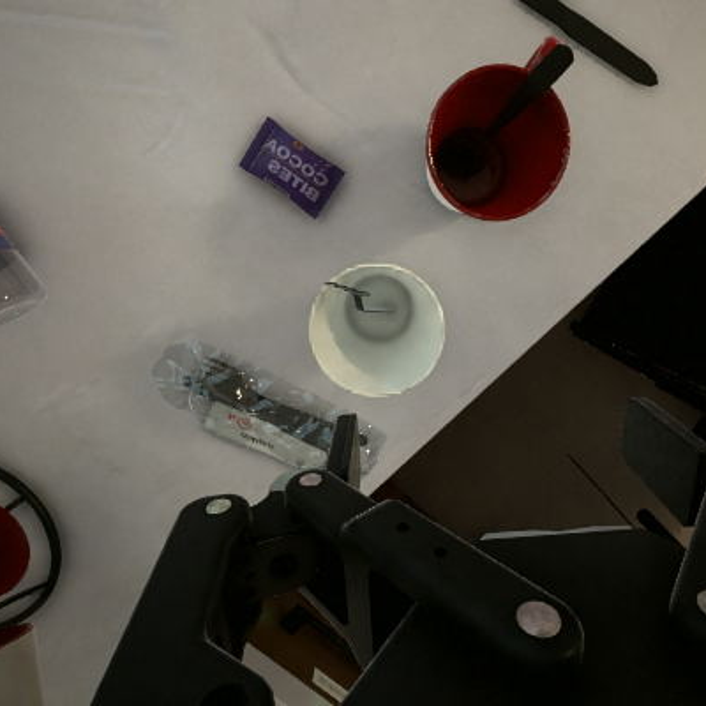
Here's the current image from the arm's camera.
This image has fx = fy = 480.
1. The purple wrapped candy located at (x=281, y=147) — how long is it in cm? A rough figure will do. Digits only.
7
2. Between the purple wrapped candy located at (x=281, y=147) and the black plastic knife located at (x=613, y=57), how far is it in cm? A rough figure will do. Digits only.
26
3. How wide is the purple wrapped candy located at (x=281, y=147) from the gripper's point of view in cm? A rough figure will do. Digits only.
4
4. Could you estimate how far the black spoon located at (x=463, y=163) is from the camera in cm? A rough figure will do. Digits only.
37
